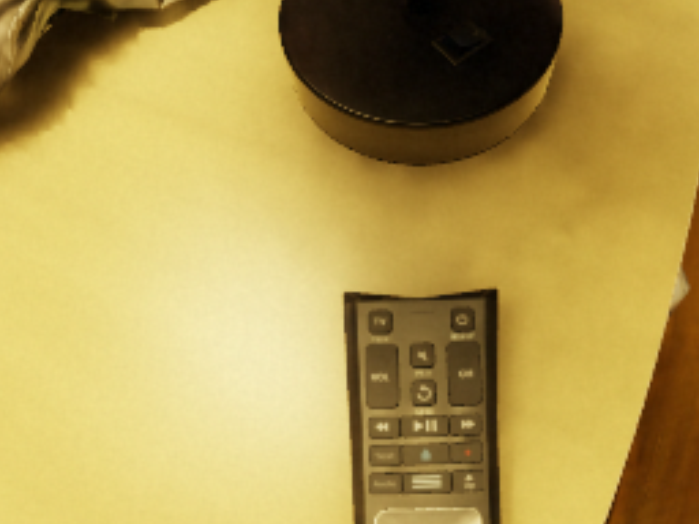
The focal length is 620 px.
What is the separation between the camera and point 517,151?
0.243m

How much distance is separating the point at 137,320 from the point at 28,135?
0.116m

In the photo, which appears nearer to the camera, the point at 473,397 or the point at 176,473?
the point at 473,397

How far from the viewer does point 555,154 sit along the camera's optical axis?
0.241 meters

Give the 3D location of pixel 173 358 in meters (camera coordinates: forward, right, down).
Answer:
(0.232, -0.068, 0.037)

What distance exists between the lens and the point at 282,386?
0.224 m

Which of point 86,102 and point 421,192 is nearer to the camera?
point 421,192

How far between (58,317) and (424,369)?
15.4 cm

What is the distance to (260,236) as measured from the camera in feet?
0.799

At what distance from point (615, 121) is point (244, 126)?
0.522ft

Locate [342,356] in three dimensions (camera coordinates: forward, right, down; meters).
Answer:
(0.225, -0.003, 0.034)

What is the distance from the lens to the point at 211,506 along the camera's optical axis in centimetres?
21.3

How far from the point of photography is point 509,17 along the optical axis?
9.00 inches

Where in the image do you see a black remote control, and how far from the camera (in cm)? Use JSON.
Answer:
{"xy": [397, 492], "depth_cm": 18.3}

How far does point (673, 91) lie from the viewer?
244mm

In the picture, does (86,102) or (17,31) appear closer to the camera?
(17,31)

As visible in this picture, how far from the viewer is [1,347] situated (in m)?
0.241

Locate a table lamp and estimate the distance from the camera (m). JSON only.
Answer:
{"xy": [481, 36], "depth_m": 0.225}

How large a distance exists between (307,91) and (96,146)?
4.17 inches
